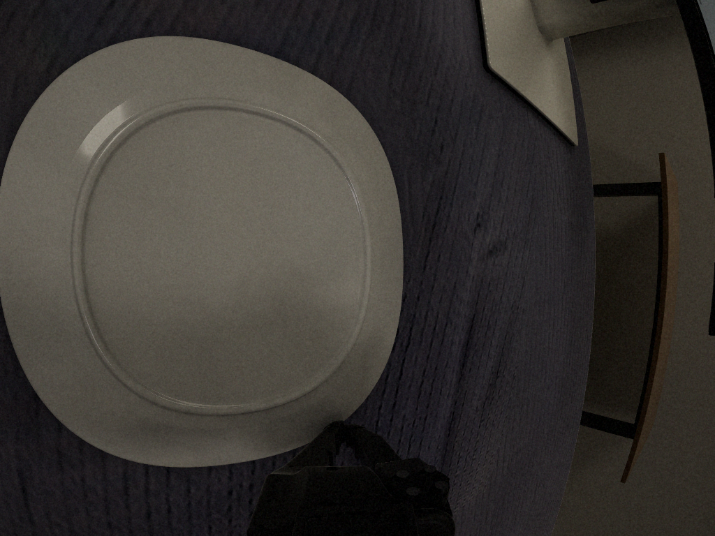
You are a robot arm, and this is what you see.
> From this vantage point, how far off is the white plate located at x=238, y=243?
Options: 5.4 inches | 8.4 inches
5.4 inches
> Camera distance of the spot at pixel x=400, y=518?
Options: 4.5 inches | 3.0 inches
3.0 inches
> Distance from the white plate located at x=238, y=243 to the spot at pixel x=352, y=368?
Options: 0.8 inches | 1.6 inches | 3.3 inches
3.3 inches
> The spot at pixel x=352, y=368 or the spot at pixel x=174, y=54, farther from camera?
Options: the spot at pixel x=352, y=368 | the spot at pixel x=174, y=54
the spot at pixel x=352, y=368
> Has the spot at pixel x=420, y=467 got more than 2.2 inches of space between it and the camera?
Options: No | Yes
Yes
